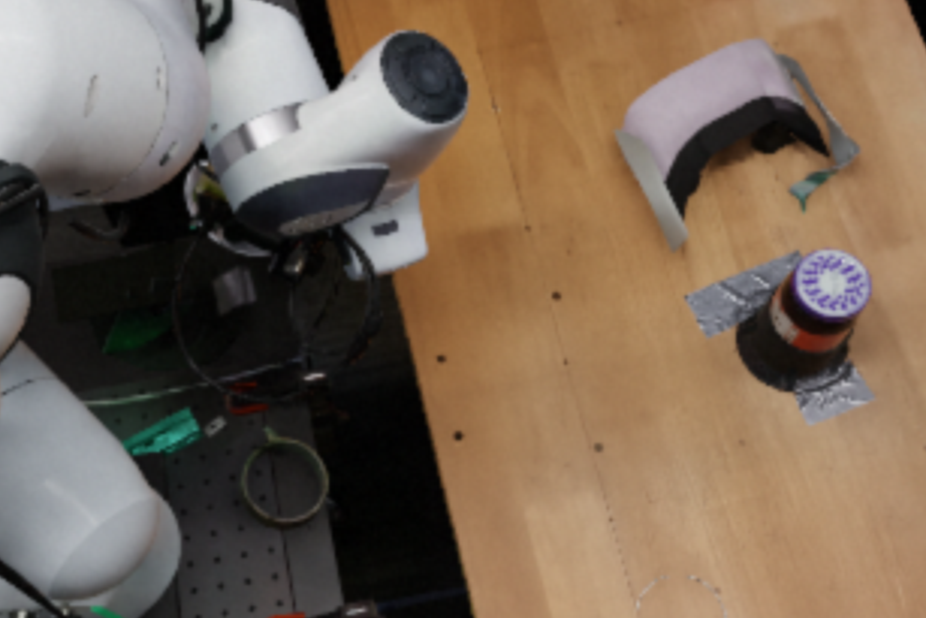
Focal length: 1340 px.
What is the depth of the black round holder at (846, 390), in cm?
129.3
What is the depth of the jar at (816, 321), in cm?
117.5
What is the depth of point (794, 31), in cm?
140.9
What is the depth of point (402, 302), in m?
1.329
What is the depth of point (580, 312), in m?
1.316
